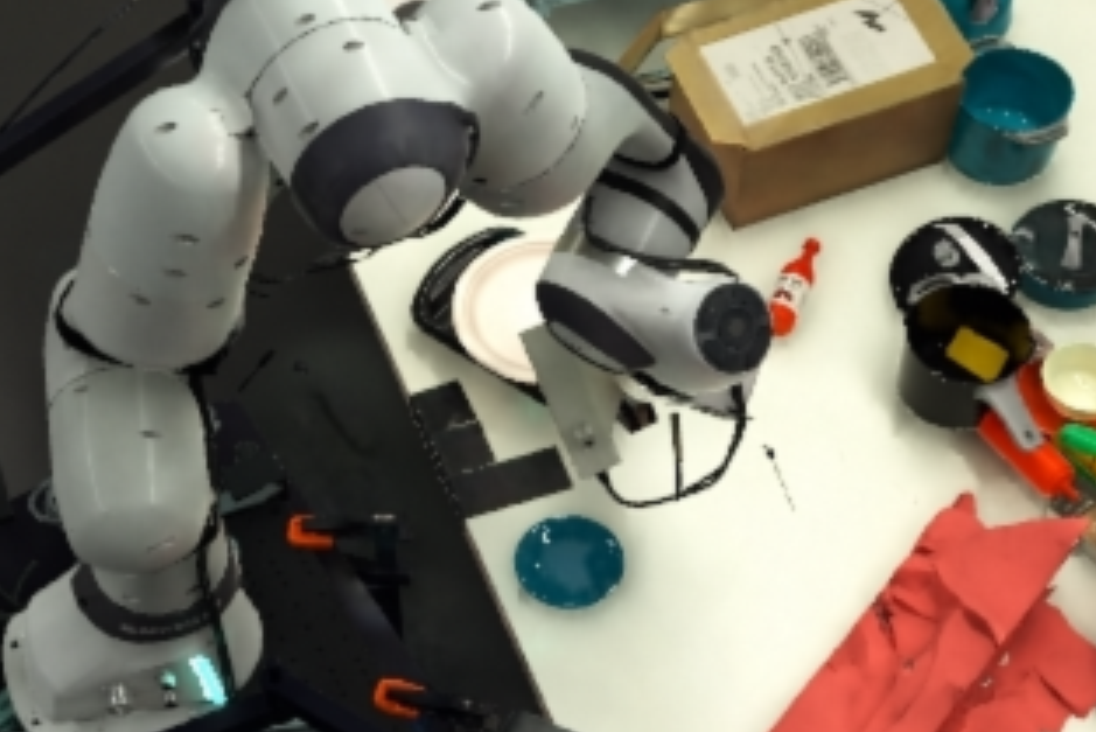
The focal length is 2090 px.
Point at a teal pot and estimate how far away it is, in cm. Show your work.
Pixel: (1006, 99)
Opposite edges: (998, 185), (1024, 49)
Apparent size = √((1024 - 998)² + (185 - 49)²) = 138 px
Physical size ≈ 13.7 cm
Distance from the camera = focal length × physical size / apparent size = 2090 × 13.7 / 138 = 207.5 cm
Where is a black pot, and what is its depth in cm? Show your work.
Pixel: (943, 401)
Opposite edges: (959, 430), (997, 290)
Apparent size = √((997 - 959)² + (430 - 290)²) = 145 px
Physical size ≈ 13.2 cm
Distance from the camera = focal length × physical size / apparent size = 2090 × 13.2 / 145 = 190.3 cm
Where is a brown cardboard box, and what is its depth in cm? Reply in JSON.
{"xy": [817, 43], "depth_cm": 202.2}
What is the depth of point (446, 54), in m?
1.294
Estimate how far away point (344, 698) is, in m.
1.826
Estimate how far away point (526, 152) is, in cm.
135.0
